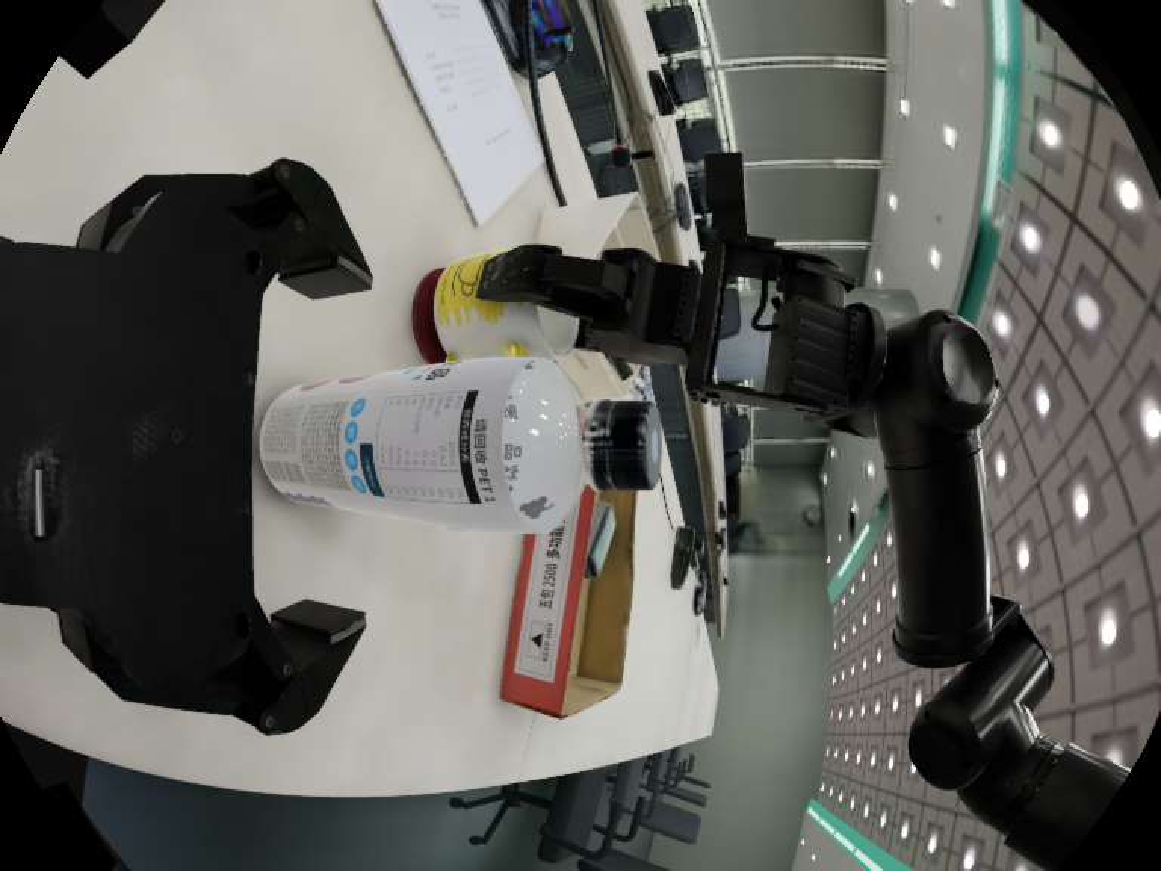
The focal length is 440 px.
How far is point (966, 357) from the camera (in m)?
0.188
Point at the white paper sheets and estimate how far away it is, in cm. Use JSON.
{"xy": [472, 82], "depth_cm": 34.1}
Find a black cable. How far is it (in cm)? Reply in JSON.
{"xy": [538, 112], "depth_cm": 44.8}
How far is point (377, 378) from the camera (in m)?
0.169
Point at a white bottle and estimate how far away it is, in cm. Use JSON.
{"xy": [522, 436], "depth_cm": 13.3}
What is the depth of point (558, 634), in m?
0.408
